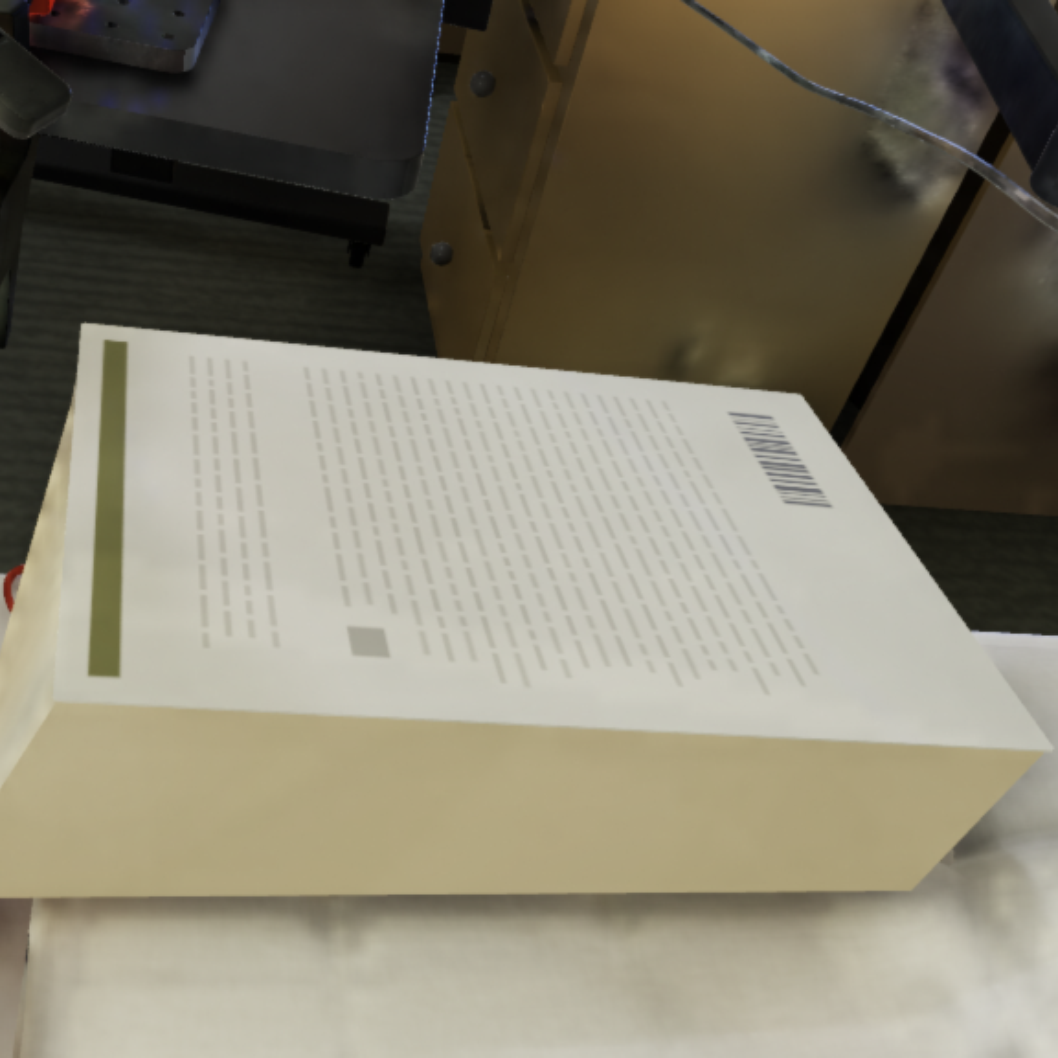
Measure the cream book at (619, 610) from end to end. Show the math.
Actual span ~ 21.4 cm
Edge pixels: (13, 610), (954, 610)
Span in pixels = 954 - 13 = 941 px
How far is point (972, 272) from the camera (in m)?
1.459
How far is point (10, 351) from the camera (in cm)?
164.1
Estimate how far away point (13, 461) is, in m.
1.511
